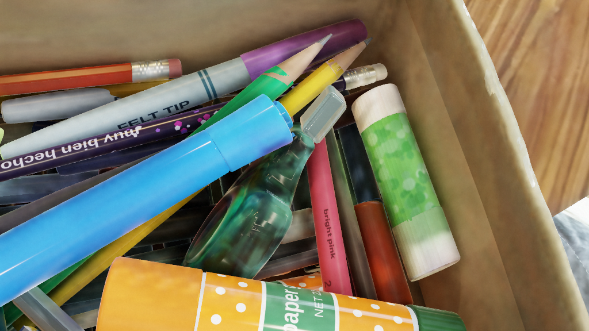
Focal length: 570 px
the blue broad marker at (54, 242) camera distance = 16 centimeters
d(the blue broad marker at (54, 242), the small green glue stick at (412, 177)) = 12 centimeters
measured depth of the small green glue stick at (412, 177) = 20 centimeters
